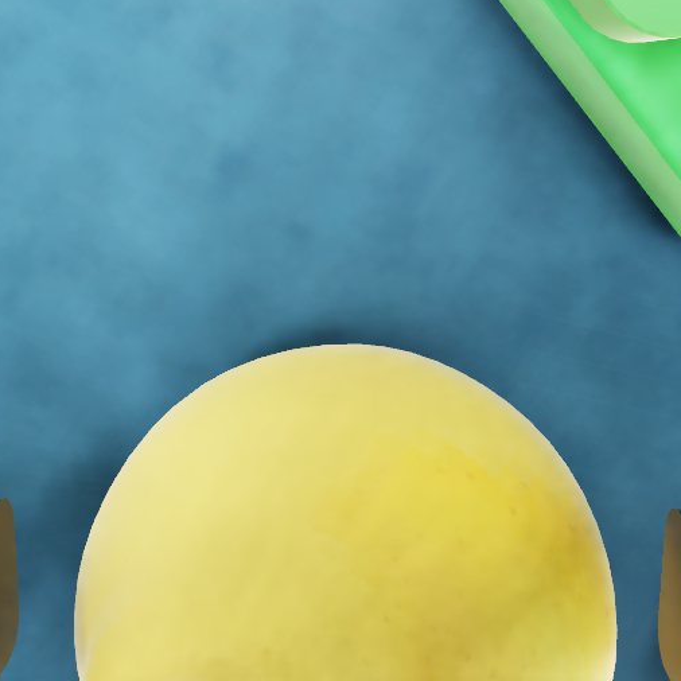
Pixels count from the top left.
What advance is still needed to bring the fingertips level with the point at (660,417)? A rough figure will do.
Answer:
Roughly 4 centimetres
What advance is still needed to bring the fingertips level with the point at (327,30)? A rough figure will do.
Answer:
Roughly 4 centimetres
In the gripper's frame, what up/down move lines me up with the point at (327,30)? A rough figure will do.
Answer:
7 centimetres up
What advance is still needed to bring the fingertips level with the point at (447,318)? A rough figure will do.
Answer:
Roughly 4 centimetres
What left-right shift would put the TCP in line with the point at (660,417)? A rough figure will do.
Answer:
5 centimetres right
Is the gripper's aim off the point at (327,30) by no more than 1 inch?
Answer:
No
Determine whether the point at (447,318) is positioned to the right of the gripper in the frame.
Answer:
Yes
